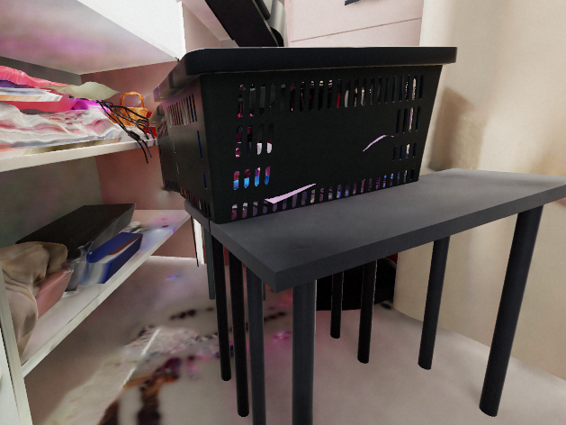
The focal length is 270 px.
the pale green sheet at (99, 92) camera distance ... 46.8 centimetres
the point at (548, 191) camera distance ... 47.4 centimetres
the black plastic basket at (299, 163) camera distance ... 40.0 centimetres
